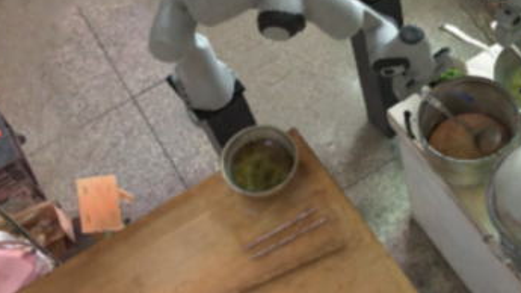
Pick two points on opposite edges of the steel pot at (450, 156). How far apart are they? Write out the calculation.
Actual size: about 30.8 cm
Opposite edges: (427, 161), (510, 92)
Size in pixels = sqrt((510 - 427)^2 + (161 - 92)^2) = 108 px
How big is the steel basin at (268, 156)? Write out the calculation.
Actual size: about 22.2 cm
Opposite edges: (219, 160), (297, 160)
Size in pixels = 297 - 219 = 78 px
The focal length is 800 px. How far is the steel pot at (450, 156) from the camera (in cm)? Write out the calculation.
Distance from the camera = focal length * actual size / size in pixels = 800 * 30.8 / 108 = 228.1 cm
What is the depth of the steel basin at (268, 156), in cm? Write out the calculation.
Distance from the camera = focal length * actual size / size in pixels = 800 * 22.2 / 78 = 227.7 cm
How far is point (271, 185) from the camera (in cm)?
230.0
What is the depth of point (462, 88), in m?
2.397
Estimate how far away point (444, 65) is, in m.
2.421
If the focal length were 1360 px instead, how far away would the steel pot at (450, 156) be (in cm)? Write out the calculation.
Distance from the camera = focal length * actual size / size in pixels = 1360 * 30.8 / 108 = 387.9 cm
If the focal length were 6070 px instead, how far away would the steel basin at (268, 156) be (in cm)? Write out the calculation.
Distance from the camera = focal length * actual size / size in pixels = 6070 * 22.2 / 78 = 1727.6 cm
